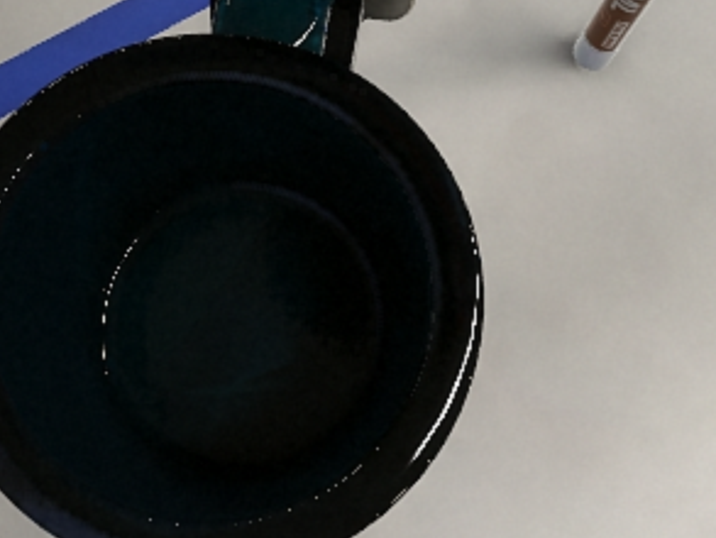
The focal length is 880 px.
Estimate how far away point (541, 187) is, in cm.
38.4
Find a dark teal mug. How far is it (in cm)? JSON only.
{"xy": [174, 348], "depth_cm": 24.0}
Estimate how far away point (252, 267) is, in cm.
24.5
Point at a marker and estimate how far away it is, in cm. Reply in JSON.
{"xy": [609, 37], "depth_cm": 37.9}
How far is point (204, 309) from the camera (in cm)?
24.2
